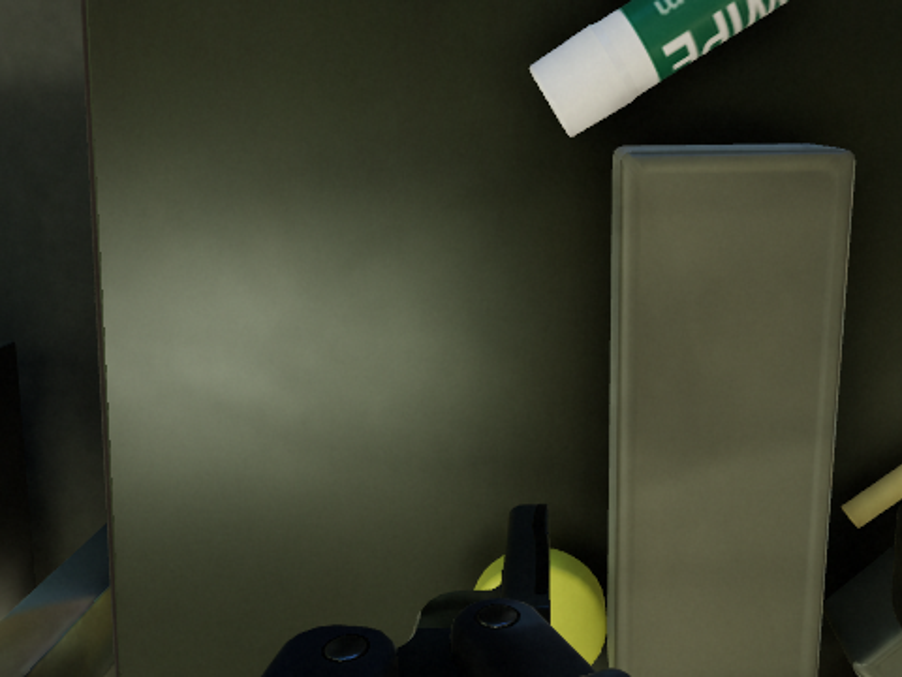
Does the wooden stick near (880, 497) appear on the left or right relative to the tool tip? right
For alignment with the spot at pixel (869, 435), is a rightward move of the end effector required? yes
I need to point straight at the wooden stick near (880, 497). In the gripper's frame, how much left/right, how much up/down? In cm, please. 4.9 centimetres right, 1.2 centimetres down
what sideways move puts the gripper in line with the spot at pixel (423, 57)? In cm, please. 5.8 centimetres left
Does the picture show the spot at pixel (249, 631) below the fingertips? yes
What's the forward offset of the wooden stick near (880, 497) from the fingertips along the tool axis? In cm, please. 5.2 centimetres
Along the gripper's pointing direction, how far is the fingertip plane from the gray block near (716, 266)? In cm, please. 3.0 centimetres
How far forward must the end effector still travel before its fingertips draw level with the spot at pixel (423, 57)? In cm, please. 5.8 centimetres
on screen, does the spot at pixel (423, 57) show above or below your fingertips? above
